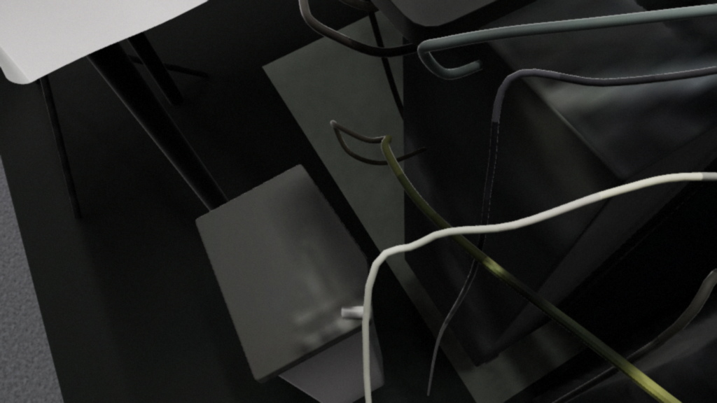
closer to camera (the thick cable located at x=581, y=82 vs pixel x=150, y=275): The thick cable located at x=581, y=82.
closer to camera (the off-white cable located at x=365, y=313 vs pixel x=24, y=399): The off-white cable located at x=365, y=313.
closer to camera (the yellow cable located at x=638, y=374 vs pixel x=500, y=17): The yellow cable located at x=638, y=374.
